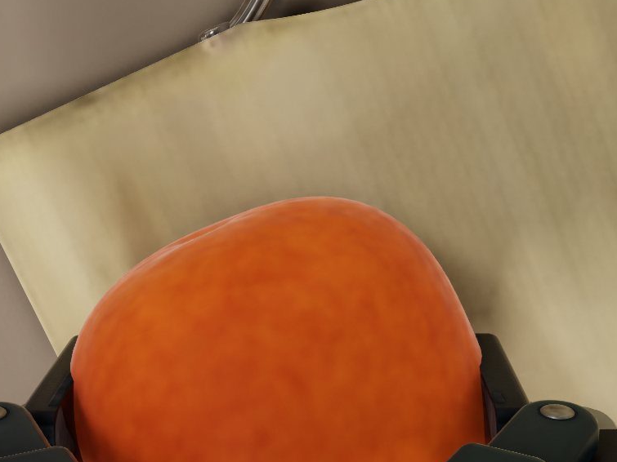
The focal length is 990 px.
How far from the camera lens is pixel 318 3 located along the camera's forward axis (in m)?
0.216

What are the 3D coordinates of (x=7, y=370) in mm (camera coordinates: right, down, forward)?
(-75, 35, 250)

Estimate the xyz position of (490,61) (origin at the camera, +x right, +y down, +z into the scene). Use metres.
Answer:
(0.037, -0.034, 0.197)

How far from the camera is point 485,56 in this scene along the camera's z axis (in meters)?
0.197

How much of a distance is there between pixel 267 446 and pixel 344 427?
0.038ft

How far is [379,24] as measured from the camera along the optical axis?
0.653 feet

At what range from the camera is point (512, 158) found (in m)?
0.201

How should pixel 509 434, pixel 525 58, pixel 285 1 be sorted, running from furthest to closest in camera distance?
pixel 285 1
pixel 525 58
pixel 509 434

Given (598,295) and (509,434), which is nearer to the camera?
(509,434)

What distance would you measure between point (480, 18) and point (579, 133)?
0.100ft

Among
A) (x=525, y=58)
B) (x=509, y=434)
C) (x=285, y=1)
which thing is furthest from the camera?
(x=285, y=1)

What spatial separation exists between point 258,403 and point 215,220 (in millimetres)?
76

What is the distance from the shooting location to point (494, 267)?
207 millimetres

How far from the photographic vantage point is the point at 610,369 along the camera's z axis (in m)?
0.208

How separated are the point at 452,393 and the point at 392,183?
0.061 metres

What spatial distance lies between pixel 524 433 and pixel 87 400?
68 millimetres

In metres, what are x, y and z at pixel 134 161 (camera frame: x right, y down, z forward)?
(-0.038, -0.015, 0.214)

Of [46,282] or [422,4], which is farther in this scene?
[46,282]

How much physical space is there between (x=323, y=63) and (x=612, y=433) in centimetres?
9.5

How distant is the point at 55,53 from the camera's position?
0.228 m

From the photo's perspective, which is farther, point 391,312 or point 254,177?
point 254,177

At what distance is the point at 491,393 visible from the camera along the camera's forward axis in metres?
0.157

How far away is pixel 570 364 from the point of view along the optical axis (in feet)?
0.687
